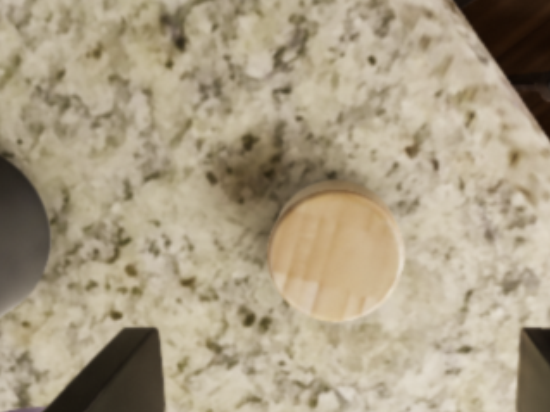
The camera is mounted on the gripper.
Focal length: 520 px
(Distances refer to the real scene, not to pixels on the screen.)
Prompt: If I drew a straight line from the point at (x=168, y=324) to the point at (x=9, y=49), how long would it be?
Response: Roughly 12.0 cm.

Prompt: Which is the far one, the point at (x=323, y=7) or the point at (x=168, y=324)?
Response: It's the point at (x=168, y=324).

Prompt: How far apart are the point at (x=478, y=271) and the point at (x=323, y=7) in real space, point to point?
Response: roughly 12.0 cm

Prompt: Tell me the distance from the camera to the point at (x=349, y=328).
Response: Approximately 21.5 cm.

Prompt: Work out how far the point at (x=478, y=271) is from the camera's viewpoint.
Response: Roughly 20.3 cm from the viewpoint.

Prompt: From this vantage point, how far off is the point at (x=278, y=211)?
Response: It's roughly 20.8 cm from the lens.

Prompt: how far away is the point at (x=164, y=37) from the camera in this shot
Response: 19.9 cm from the camera.

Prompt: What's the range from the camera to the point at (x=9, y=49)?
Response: 20.8 cm, roughly.

